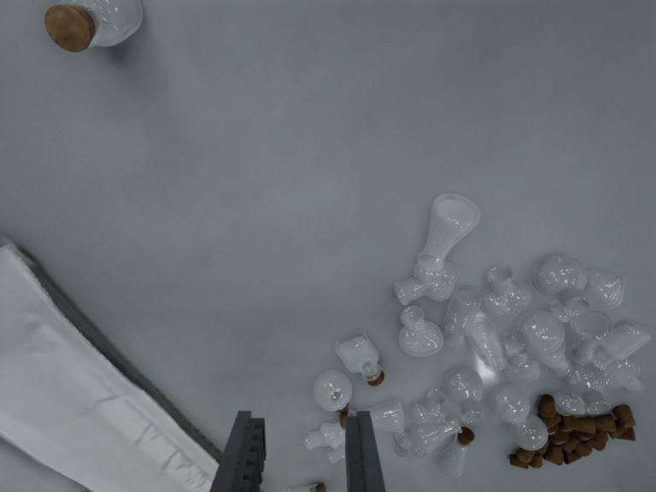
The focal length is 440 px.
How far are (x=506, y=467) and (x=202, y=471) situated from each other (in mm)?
191

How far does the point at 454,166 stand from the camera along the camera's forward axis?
14.3 cm

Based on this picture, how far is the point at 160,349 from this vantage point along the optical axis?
0.666 ft

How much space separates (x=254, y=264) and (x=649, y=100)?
0.460 ft

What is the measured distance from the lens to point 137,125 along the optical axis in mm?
134

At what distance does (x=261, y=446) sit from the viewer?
11.1 cm

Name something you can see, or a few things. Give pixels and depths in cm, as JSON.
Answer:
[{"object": "cone bottle", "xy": [447, 213], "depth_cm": 14.0}, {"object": "small corked square bottle", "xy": [354, 350], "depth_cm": 19.1}, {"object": "small clear bottle", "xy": [431, 432], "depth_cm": 23.3}, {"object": "brown stopper", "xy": [544, 407], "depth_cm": 22.6}, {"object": "tube bottle", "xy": [489, 351], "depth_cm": 18.7}, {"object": "small corked round bottle", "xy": [326, 396], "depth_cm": 20.0}]

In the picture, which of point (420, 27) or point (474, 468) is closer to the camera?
point (420, 27)

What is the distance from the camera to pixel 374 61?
0.401ft

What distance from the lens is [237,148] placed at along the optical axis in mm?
139

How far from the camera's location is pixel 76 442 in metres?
0.216

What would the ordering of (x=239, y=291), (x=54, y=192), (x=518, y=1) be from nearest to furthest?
(x=518, y=1), (x=54, y=192), (x=239, y=291)

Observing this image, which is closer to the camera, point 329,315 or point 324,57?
point 324,57

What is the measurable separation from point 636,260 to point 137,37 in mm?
190

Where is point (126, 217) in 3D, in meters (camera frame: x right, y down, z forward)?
(-0.072, -0.010, 0.155)

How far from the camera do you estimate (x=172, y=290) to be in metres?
0.179

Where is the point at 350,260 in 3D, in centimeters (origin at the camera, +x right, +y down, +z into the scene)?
(0.9, 0.5, 16.9)

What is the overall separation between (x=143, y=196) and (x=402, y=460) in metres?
0.227
